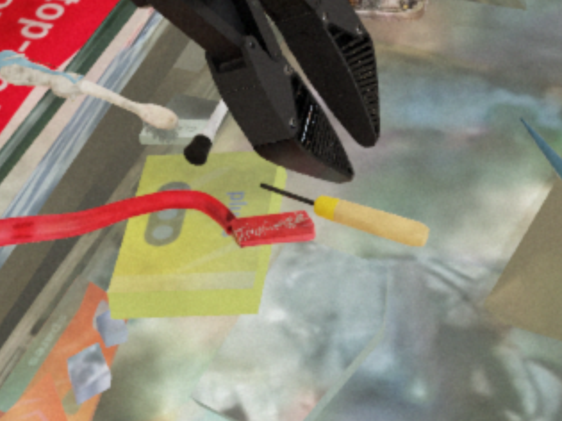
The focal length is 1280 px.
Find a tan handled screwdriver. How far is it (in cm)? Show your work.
Position in the image: (384, 225)
Endpoints: (260, 185), (427, 238)
Apparent span = √((427 - 260)² + (238 - 185)²) = 175 px
True span ≈ 9.8 cm
Depth = focal length · true span / apparent span = 1280 · 9.8 / 175 = 71.7 cm
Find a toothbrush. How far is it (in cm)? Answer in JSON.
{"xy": [4, 63], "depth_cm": 78.7}
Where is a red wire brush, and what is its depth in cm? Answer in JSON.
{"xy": [45, 229], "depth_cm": 68.7}
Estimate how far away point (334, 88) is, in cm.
63.2
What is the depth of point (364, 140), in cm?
64.7
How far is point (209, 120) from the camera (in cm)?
72.8
